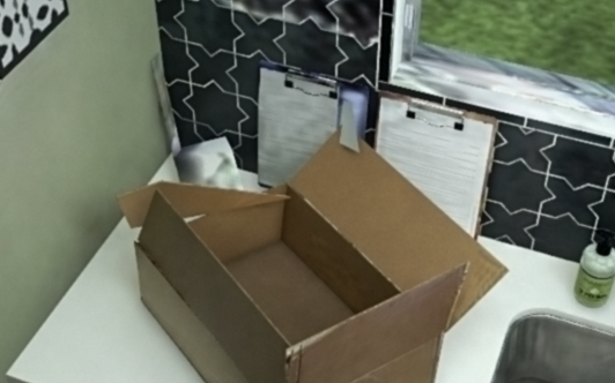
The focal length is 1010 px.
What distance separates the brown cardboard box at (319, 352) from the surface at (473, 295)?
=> The distance is about 0.32 m.
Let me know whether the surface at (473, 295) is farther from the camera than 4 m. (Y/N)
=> N
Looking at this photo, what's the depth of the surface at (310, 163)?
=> Maybe 1.92 m.
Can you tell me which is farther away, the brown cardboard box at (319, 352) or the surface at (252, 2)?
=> I think the surface at (252, 2).
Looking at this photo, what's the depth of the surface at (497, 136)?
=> Around 1.87 m.
